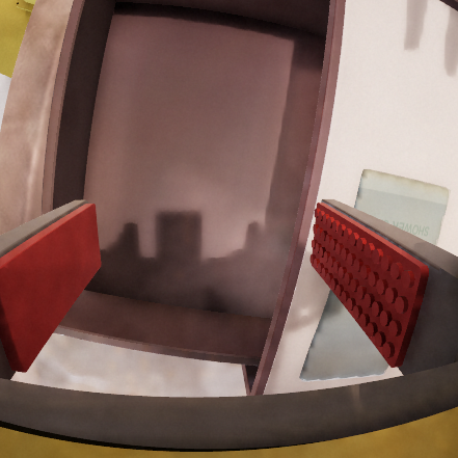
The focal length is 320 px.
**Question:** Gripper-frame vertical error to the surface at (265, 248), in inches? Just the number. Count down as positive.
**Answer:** 1.8

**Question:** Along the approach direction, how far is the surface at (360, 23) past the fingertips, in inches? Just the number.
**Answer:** 1.3

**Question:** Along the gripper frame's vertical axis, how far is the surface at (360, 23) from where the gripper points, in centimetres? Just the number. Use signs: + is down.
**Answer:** -8.8

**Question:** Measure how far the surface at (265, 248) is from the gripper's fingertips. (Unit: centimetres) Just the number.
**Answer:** 12.5

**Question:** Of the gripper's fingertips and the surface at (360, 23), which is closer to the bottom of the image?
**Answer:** the gripper's fingertips

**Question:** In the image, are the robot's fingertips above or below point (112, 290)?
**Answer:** above

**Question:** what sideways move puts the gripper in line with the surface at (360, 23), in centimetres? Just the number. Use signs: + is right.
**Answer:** 7.1

